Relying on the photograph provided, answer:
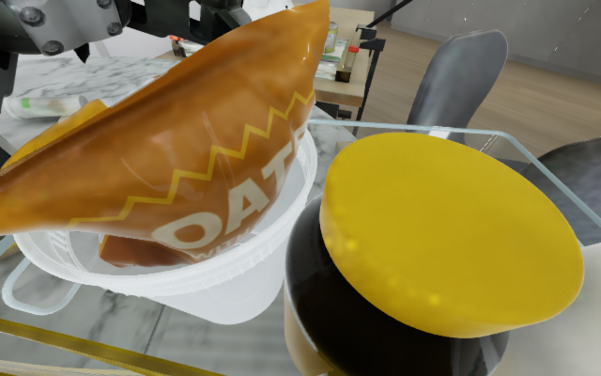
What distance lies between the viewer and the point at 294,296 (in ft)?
0.225

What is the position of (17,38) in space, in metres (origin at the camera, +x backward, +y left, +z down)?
(-0.072, 0.093, -0.049)

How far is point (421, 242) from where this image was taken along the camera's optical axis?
0.138ft

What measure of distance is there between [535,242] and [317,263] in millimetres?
48

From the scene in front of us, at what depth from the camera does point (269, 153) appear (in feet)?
0.262

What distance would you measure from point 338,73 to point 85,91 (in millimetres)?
534

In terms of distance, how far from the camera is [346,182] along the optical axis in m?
0.052

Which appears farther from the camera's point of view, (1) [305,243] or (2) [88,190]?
(1) [305,243]

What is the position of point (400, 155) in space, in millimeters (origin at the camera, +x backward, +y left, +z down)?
(-61, -28, -9)

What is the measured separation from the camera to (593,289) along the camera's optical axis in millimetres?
51

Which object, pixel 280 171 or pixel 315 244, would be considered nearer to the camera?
pixel 315 244

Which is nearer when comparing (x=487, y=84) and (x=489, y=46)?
(x=489, y=46)

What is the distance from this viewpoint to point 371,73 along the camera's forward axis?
2.169 feet

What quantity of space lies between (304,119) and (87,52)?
4.34 inches

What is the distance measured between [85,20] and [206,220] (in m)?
0.090

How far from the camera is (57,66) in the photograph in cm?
47.7

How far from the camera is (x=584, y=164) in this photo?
354 mm
